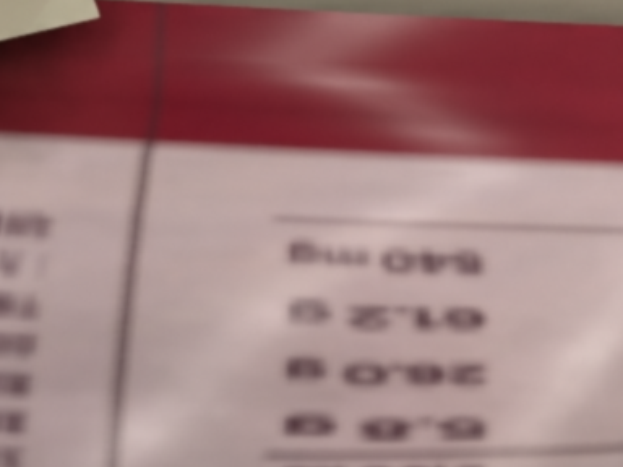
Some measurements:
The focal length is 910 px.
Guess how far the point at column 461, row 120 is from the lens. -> 7.8 cm
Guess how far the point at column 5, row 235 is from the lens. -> 7.2 cm
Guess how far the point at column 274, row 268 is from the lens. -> 7.3 cm
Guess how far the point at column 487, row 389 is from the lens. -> 7.5 cm
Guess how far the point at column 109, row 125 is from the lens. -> 7.5 cm
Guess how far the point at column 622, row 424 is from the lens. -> 7.8 cm
